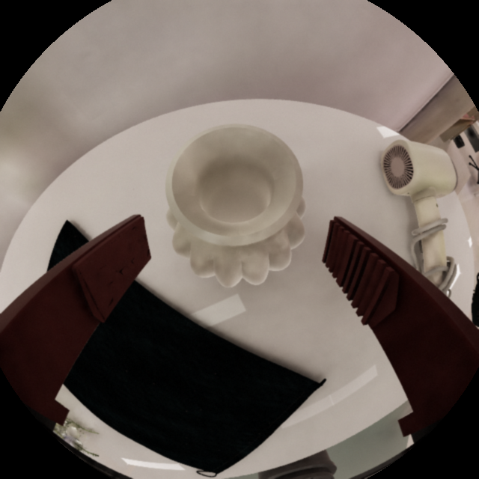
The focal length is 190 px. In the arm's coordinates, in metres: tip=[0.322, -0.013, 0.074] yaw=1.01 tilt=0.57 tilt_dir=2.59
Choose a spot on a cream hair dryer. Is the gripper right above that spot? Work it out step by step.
Cream hair dryer: pixel (434, 172)
Where the gripper would land: (238, 254)
Error right in the image ≈ 0.217 m
Error up in the image ≈ 0.082 m
Image right, in the arm's axes = (cos(yaw), sin(yaw)) = (cos(1.01), sin(1.01)) = (0.532, 0.847)
Image up, in the arm's axes = (-sin(yaw), cos(yaw)) = (-0.847, 0.532)
Move = error right × image right + error up × image up = 0.217 × (0.532, 0.847) + 0.082 × (-0.847, 0.532) = (0.046, 0.227) m
New position = tip + move = (0.322, -0.013) + (0.046, 0.227) = (0.368, 0.214) m
Distance to move = √(0.046² + 0.227²) = 0.232 m
Lined up (within 0.02 m)? 0.232 ≥ 0.02, so no
